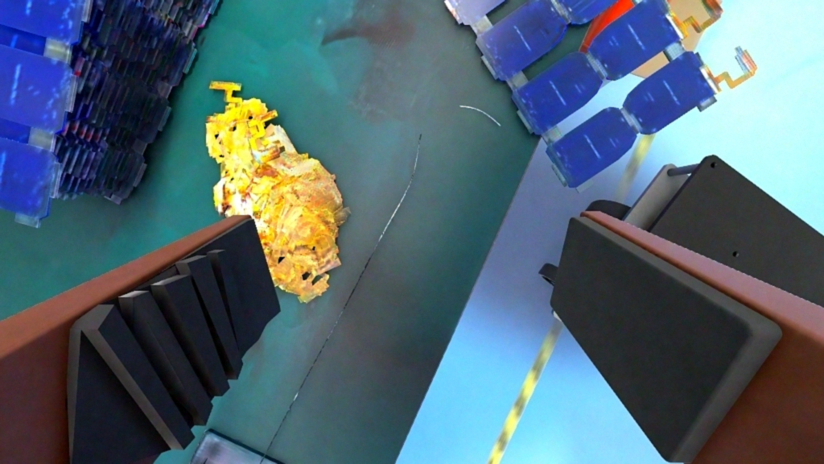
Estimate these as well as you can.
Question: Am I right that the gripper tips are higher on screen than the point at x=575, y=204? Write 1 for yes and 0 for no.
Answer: 0

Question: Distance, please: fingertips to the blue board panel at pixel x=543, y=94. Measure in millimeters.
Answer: 167 mm

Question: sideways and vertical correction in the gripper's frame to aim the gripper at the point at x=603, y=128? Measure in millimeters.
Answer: Right: 124 mm, up: 29 mm

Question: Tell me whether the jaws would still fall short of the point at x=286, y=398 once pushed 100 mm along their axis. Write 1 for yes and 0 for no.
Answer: 0

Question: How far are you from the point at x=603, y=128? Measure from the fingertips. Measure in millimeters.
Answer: 180 mm

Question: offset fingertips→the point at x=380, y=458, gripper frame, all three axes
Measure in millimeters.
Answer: Left: 25 mm, down: 195 mm, forward: 52 mm

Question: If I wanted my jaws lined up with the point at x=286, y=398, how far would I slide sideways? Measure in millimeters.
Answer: Left: 94 mm

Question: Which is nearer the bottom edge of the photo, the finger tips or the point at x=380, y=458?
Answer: The point at x=380, y=458

